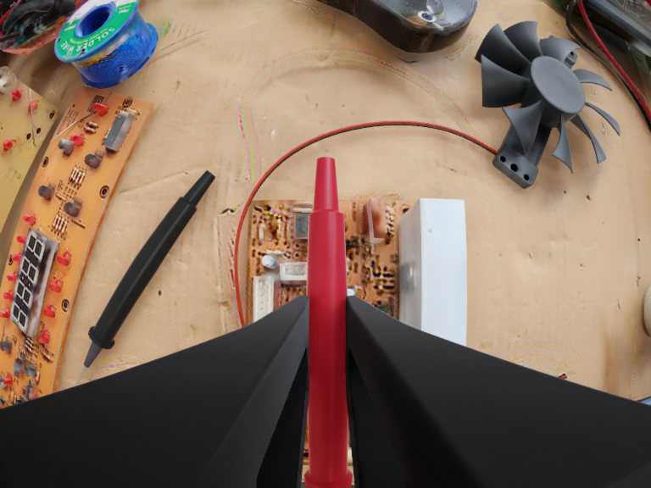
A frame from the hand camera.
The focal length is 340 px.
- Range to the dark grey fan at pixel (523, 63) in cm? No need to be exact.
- 13 cm
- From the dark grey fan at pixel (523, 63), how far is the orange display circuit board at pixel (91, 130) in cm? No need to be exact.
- 23 cm
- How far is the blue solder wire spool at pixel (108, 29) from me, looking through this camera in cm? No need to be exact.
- 12 cm
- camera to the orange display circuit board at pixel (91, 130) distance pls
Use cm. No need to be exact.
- 14 cm
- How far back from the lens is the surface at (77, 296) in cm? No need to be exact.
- 13 cm
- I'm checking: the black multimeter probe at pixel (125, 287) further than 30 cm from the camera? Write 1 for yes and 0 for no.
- 0
